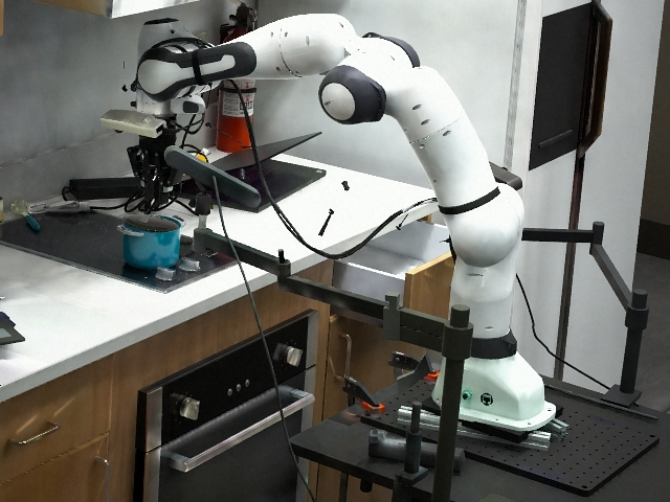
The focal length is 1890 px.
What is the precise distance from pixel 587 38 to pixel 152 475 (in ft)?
5.264

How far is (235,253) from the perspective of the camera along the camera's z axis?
3.022m

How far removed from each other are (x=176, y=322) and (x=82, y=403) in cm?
26.6

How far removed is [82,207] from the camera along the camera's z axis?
3.962 m

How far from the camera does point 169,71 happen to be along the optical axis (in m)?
3.405

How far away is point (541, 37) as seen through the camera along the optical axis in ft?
13.808

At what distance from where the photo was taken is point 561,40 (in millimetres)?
4308

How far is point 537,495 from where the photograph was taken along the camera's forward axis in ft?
10.346

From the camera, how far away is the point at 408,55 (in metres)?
3.314

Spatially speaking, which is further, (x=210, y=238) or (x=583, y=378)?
(x=583, y=378)

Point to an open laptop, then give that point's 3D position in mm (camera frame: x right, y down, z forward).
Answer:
(294, 181), at (-91, -158, 4279)

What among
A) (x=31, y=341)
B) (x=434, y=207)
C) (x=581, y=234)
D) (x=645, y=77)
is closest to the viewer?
(x=31, y=341)

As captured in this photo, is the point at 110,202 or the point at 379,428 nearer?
the point at 379,428

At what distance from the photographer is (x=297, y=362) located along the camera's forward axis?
383.9 cm

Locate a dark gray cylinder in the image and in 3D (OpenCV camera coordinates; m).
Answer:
(388, 449), at (0.092, 0.339, 3.224)

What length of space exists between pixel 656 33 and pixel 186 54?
1.821 metres

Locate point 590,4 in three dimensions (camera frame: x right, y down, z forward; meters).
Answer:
(0.599, -0.577, 4.413)

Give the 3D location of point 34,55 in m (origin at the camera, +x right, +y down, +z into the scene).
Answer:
(-0.630, -0.409, 3.948)

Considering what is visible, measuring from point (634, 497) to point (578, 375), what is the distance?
1685 millimetres
